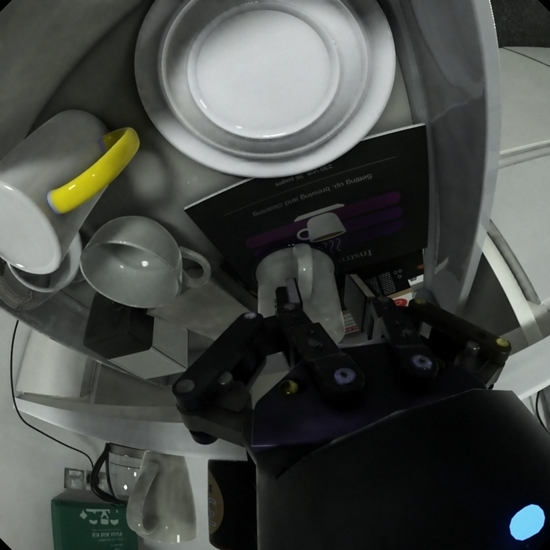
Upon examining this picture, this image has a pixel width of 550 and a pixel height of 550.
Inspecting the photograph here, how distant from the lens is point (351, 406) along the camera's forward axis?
0.212ft

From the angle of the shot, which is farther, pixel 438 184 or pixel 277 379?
pixel 277 379

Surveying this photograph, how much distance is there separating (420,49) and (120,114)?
20.7 cm

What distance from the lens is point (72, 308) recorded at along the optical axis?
12.79 inches

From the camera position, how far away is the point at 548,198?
161mm

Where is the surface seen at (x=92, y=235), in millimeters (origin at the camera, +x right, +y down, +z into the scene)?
(-196, -42, 231)

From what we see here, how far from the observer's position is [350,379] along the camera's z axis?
6.6 cm

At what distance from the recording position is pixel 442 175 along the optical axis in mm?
172

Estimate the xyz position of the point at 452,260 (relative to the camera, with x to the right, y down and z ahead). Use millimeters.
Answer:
(183, -15, 227)

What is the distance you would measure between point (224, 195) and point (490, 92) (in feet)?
0.65

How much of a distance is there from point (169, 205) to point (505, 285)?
311 millimetres

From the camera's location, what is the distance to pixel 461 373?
68 millimetres

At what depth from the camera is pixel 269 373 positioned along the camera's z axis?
0.40 m

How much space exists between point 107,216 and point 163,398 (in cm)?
41.4

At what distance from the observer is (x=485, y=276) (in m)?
0.20

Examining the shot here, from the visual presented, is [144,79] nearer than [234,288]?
Yes
